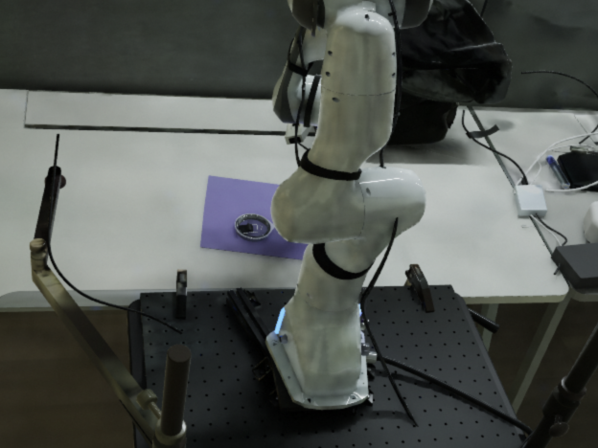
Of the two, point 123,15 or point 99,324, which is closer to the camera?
point 123,15

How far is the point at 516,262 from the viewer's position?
6.559ft

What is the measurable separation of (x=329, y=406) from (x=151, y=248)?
61.3cm

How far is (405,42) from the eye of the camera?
2.063 meters

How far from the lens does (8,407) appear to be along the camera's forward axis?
2289mm

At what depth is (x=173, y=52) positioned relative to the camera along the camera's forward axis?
2.211 m

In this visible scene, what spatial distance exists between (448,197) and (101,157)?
888 mm

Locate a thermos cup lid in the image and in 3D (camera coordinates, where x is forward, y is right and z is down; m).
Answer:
[249, 227], at (1.913, -0.114, 0.008)

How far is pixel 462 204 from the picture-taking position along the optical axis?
2.136m

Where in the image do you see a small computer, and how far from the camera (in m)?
(586, 261), 1.983 m

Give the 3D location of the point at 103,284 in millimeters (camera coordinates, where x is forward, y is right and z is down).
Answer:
(1724, -408, 127)

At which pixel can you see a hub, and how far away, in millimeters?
(524,199), 2158 millimeters

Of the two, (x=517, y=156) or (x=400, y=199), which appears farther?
(x=517, y=156)

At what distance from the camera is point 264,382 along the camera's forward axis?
148.5 cm

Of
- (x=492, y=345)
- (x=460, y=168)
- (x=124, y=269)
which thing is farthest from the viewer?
(x=492, y=345)

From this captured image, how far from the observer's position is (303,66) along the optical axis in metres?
1.492

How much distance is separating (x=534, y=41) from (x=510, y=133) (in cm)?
26.8

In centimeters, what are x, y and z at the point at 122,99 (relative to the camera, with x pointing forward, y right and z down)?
(223.4, -48.0, -33.9)

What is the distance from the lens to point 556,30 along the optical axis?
2.376 meters

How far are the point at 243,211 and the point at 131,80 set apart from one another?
1.836ft
